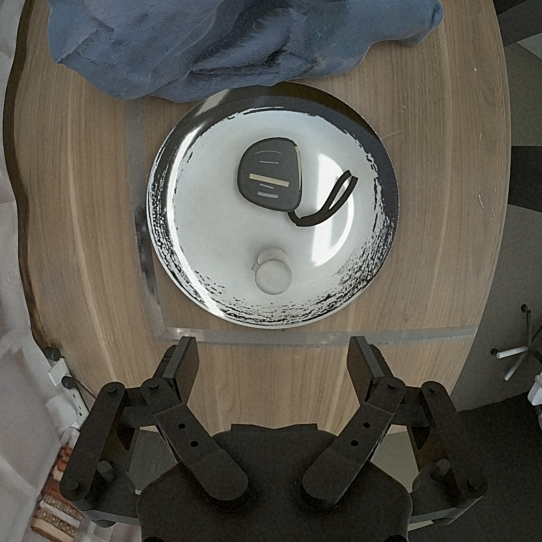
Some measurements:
camera-to-dark grey rounded case at 261,183 distance ... 238 millimeters.
depth of pixel 170,382 ... 110 millimeters.
more distant: pixel 413,463 or pixel 280,230 ... Pixel 413,463.
3D dist the dark grey rounded case at 261,183 to pixel 280,230 ... 61 millimeters.
distance from camera to pixel 24,413 ... 239 millimeters.
pixel 142,406 depth from viewpoint ... 96 millimeters.
